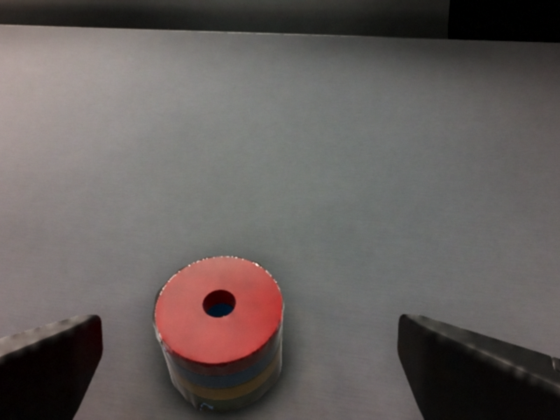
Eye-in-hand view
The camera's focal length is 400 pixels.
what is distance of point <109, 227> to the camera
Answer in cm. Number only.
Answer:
20.9
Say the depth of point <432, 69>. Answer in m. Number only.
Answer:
0.366
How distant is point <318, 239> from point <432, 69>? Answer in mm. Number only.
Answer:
244
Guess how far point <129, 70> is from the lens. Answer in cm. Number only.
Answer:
36.5
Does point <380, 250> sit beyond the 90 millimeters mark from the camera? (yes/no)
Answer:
Yes
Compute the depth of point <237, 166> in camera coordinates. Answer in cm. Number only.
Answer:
25.1
